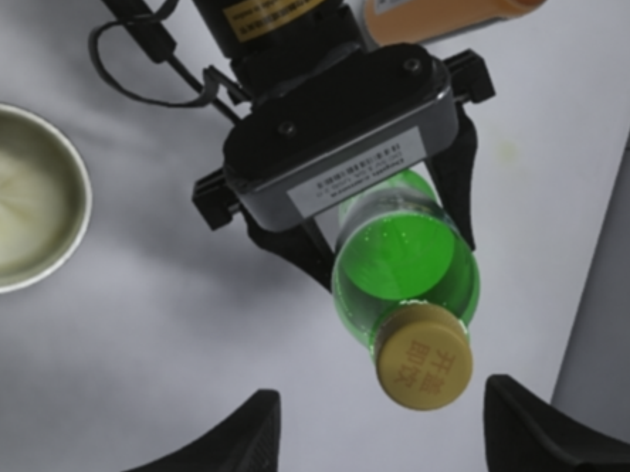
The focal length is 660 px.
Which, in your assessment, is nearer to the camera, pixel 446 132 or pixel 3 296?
pixel 446 132

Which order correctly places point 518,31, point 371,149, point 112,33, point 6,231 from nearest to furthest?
point 371,149, point 6,231, point 112,33, point 518,31

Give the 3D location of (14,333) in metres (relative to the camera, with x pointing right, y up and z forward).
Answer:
(-0.167, -0.055, 0.383)

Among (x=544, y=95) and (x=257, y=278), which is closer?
(x=257, y=278)

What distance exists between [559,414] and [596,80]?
503 millimetres

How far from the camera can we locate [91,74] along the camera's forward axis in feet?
1.274

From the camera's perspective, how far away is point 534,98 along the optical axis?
0.532 m

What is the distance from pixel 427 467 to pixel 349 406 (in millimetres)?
92

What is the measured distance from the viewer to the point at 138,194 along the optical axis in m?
0.405

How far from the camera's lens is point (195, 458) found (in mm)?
123

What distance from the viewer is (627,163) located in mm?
580

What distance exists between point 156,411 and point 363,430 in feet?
0.504

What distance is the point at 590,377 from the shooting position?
0.543 m

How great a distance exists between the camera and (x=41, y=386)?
15.40 inches

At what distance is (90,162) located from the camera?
0.392 metres

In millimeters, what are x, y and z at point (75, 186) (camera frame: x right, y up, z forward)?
(-133, 28, 377)

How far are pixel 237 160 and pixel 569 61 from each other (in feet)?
1.410

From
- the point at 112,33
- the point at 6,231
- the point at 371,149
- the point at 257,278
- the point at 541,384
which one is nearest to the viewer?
the point at 371,149

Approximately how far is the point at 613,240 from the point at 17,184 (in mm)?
472

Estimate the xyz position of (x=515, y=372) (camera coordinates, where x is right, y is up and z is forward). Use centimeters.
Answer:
(17.0, -11.5, 54.6)

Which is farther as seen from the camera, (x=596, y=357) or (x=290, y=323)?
(x=596, y=357)

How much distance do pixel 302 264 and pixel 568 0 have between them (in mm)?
382

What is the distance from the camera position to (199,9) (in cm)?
26.0
